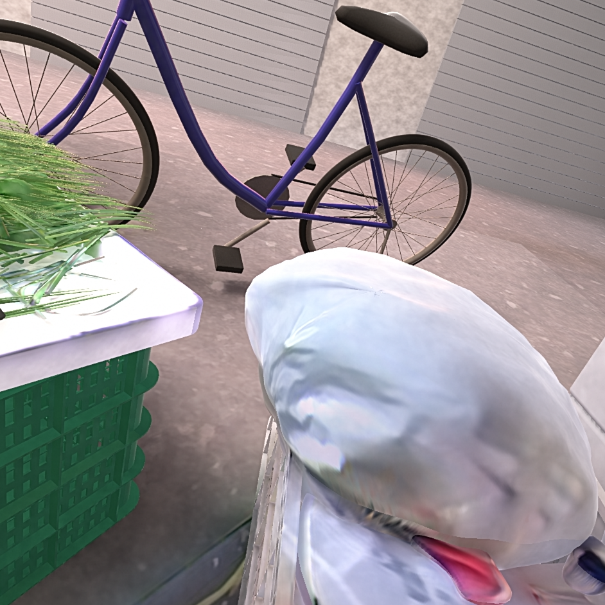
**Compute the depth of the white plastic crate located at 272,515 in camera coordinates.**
59.0 cm

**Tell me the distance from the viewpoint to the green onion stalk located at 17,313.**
48.1 cm

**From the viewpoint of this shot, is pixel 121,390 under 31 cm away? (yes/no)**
No

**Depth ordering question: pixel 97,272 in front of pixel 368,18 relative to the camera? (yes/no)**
Yes

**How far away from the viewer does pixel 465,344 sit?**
41.8 cm

